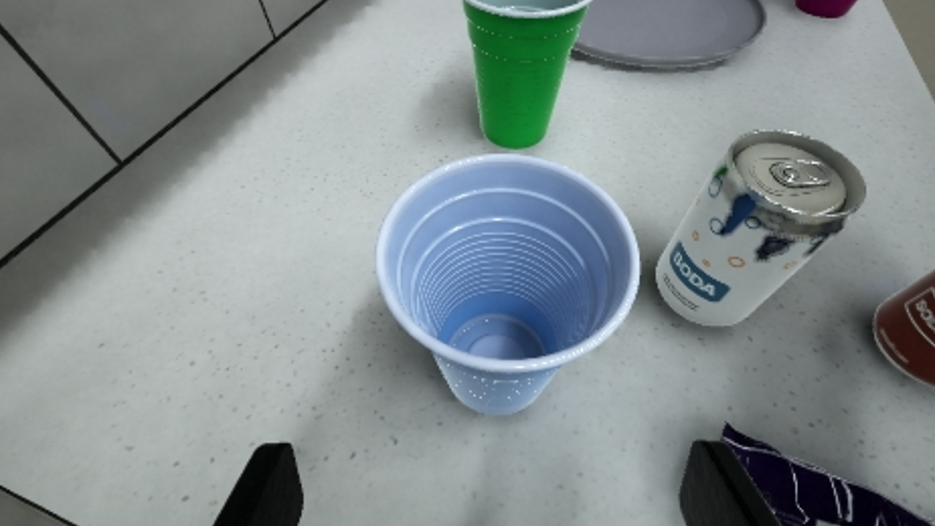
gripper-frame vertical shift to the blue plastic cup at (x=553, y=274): down by 1.4 centimeters
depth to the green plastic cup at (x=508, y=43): 26.8 centimeters
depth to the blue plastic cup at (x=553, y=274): 20.6 centimeters
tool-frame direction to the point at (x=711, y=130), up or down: up
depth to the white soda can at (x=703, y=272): 21.8 centimeters
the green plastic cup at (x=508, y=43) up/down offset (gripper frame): up by 8.9 centimeters
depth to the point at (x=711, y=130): 36.5 centimeters
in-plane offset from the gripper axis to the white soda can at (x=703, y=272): right by 11.2 centimeters; down by 1.9 centimeters
